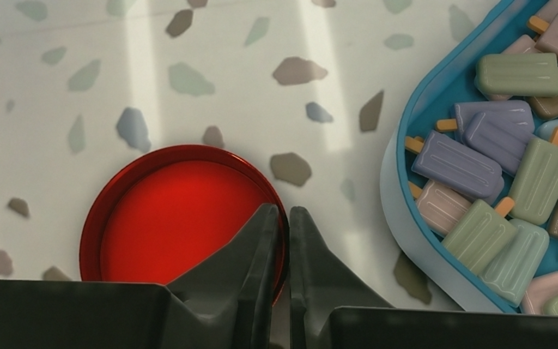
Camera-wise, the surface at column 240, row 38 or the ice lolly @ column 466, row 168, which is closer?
ice lolly @ column 466, row 168
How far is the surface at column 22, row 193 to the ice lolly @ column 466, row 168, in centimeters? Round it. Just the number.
16
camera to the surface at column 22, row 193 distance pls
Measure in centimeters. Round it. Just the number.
18
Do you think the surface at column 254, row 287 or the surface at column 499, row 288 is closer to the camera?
surface at column 254, row 287
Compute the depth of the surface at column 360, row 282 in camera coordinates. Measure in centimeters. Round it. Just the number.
9
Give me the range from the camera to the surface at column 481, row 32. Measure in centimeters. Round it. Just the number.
14
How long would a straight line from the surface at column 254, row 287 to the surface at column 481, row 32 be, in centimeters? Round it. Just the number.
11
